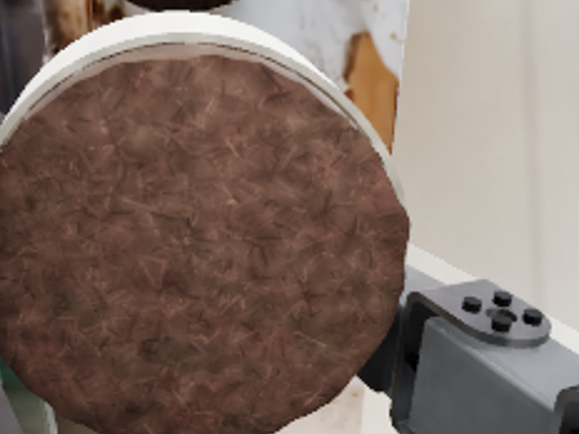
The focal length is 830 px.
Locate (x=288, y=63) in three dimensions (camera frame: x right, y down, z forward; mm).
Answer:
(-1, -30, 163)

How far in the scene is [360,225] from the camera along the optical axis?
171mm

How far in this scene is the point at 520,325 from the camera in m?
0.174

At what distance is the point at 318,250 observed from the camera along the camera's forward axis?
0.171 m

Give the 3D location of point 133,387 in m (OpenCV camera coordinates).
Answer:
(-0.034, 0.037, 0.177)

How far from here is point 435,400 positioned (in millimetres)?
182

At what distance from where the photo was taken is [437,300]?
0.181 meters

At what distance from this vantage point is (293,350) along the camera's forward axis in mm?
180

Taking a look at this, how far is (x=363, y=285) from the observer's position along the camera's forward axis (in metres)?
0.177

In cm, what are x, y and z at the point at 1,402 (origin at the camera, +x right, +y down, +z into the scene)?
(-3.2, 2.1, 9.1)

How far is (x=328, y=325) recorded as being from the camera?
17.9 centimetres

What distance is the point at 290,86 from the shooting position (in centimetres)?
15.6
